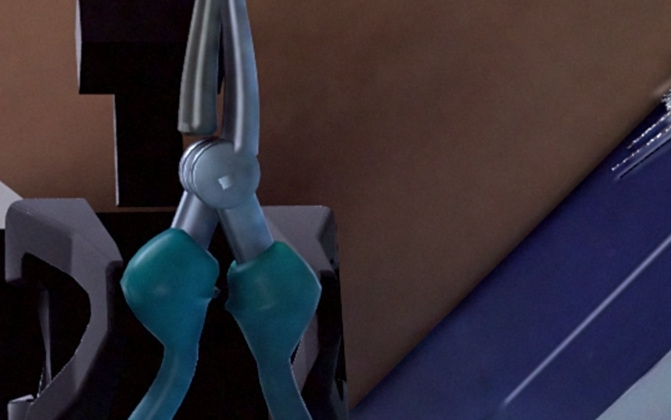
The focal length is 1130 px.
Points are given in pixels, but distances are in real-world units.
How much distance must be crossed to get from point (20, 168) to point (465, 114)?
0.738ft

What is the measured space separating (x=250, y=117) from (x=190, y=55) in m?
0.016

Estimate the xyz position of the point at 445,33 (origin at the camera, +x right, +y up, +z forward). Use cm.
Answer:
(5.3, 8.6, 56.0)

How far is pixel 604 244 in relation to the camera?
549 millimetres

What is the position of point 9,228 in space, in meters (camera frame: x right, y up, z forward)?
(-0.081, -0.005, 0.274)

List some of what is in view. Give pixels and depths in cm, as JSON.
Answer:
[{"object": "teal handled pliers", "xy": [272, 288], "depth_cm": 21.4}]

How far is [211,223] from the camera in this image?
21.5 cm

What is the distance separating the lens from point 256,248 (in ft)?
0.710

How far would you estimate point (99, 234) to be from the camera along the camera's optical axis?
239 millimetres

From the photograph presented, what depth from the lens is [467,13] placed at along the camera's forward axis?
1.831 ft

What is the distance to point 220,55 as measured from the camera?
1.055 ft

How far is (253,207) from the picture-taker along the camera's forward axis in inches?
8.45

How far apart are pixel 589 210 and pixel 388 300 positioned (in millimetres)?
112

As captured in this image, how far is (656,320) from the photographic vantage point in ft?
1.603
